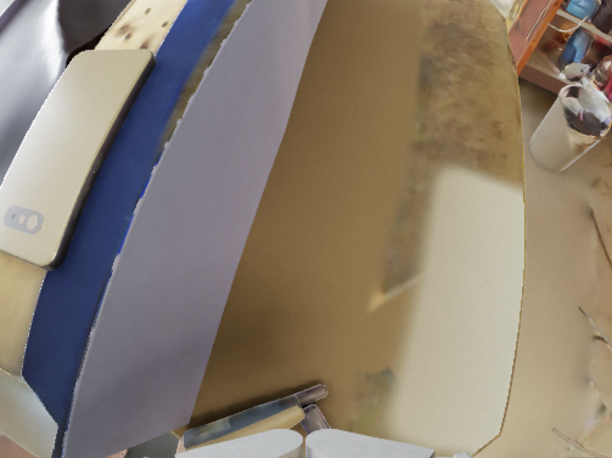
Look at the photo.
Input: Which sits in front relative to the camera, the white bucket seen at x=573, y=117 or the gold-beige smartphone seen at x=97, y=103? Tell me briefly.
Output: It looks like the gold-beige smartphone is nearer.
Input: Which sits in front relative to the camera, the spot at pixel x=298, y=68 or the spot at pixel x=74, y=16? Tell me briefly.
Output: It looks like the spot at pixel x=74, y=16 is nearer.
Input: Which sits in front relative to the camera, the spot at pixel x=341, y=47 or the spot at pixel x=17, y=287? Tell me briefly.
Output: It looks like the spot at pixel x=17, y=287 is nearer.
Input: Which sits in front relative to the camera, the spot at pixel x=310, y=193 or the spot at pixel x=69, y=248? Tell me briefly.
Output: It looks like the spot at pixel x=69, y=248 is nearer.
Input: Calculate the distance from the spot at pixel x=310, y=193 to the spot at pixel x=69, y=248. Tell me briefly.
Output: 31.6 centimeters or so.
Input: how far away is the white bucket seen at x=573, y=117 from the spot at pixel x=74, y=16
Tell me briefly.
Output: 161.2 centimeters
